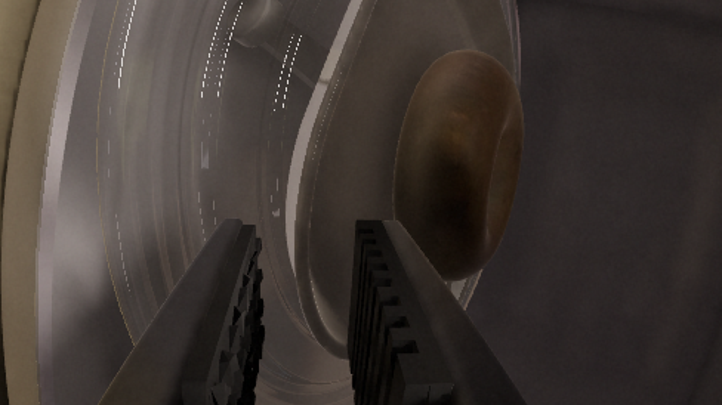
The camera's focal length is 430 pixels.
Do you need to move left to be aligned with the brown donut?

no

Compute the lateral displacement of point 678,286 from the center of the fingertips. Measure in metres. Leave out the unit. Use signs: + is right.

0.220

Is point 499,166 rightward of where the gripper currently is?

yes

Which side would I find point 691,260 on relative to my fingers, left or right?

right

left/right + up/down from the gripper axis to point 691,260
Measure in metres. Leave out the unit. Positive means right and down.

[0.225, 0.040]

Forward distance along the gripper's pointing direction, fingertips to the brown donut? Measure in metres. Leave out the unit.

0.052

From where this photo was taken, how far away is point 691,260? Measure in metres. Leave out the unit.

0.177

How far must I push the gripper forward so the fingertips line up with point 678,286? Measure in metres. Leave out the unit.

0.100

